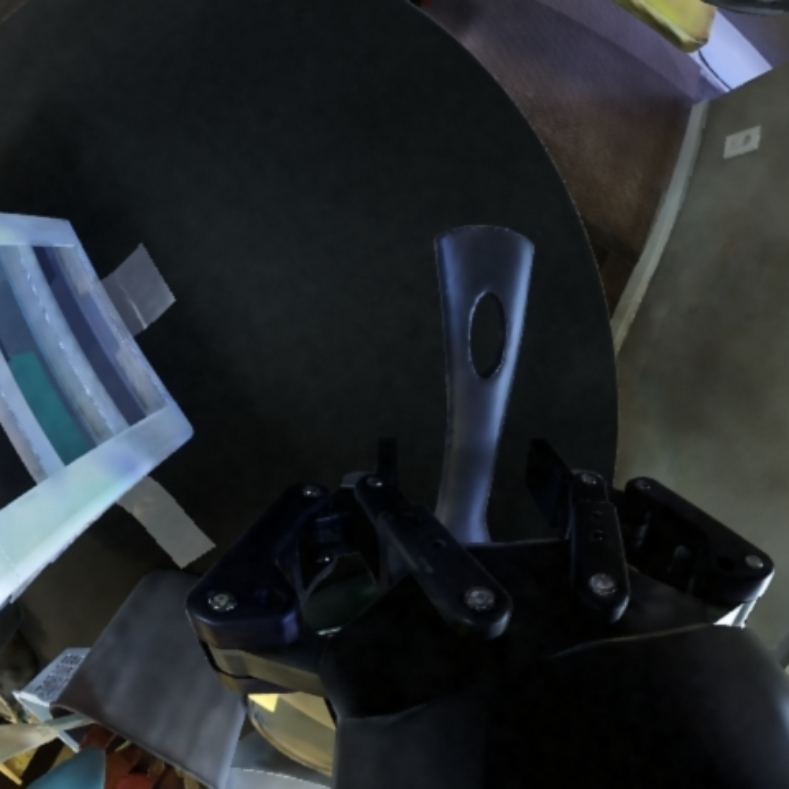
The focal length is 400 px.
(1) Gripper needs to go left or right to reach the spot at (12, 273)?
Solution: left
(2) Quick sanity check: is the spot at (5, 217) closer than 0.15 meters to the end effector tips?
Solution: no
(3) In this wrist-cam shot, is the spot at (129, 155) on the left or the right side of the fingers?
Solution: left
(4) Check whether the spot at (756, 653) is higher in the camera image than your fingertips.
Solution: no
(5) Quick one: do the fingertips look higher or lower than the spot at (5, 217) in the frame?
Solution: lower
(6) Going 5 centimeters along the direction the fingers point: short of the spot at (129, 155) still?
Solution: yes
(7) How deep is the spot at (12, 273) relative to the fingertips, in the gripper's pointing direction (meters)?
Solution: about 0.016 meters
